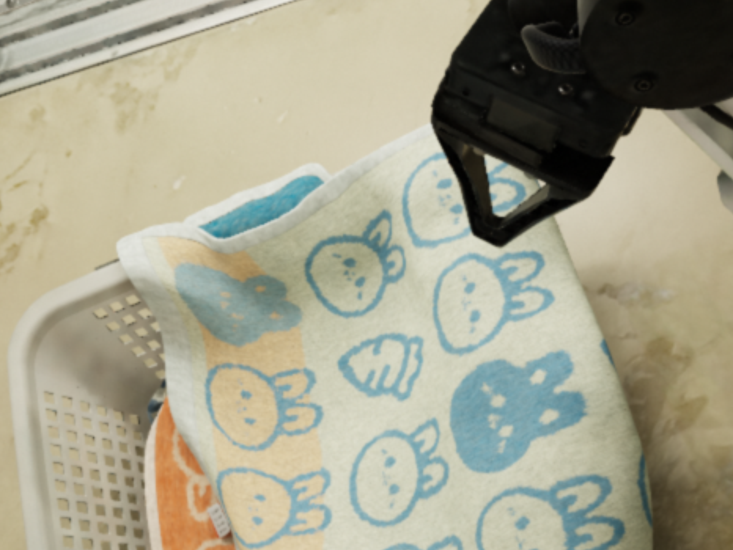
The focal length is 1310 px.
**Question:** Is it the case that the rabbit pattern towel at (356, 494) lies farther from the camera than the surface at (139, 377)?
**Answer:** No

**Question:** Measure the rabbit pattern towel at (356, 494) to the white plastic basket at (40, 363), straight line. Report lengths in centimeters.
**Answer:** Estimated: 19.6 cm.

**Question:** Please compute the straight-line distance between the surface at (375, 308) and the surface at (445, 289). Report lengths in centimeters.
**Answer:** Looks like 6.4 cm.

**Question:** How far from the camera would you say the white plastic basket at (40, 363) is? Report lengths in centimeters.
**Answer:** The white plastic basket at (40, 363) sits about 71.6 cm away.

